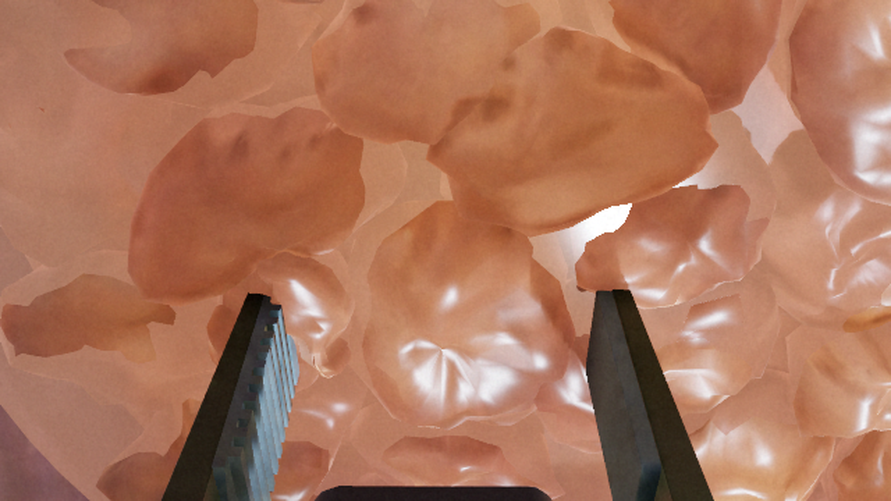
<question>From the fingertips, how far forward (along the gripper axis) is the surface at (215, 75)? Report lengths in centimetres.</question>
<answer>Approximately 0.6cm.</answer>
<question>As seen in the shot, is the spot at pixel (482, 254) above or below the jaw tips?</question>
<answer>Above.</answer>
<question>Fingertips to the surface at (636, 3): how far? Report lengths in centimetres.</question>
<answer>Approximately 7.5cm.</answer>
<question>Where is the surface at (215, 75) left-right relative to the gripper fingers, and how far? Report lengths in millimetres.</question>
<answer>Left 40mm.</answer>
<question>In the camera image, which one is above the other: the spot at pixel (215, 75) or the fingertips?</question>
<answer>The spot at pixel (215, 75).</answer>
